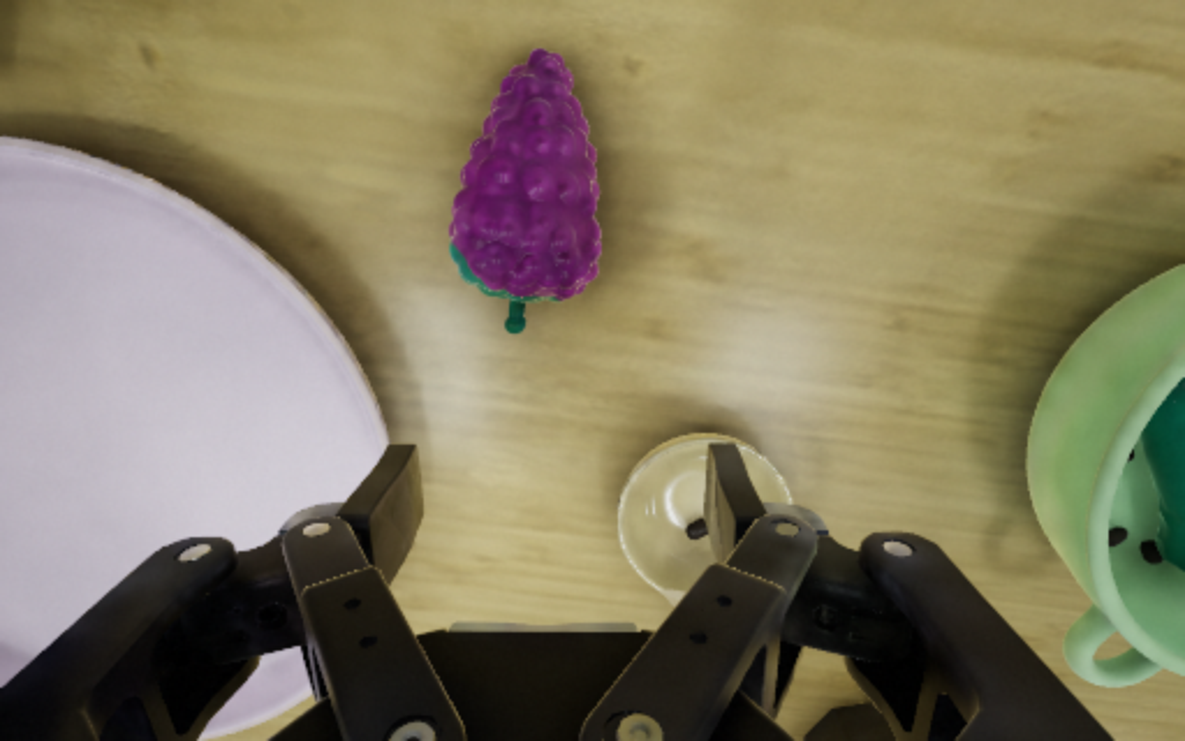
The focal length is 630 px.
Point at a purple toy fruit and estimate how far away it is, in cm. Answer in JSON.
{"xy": [519, 211], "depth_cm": 17.9}
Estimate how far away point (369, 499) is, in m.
0.13
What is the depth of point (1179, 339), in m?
0.18
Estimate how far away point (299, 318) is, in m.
0.23
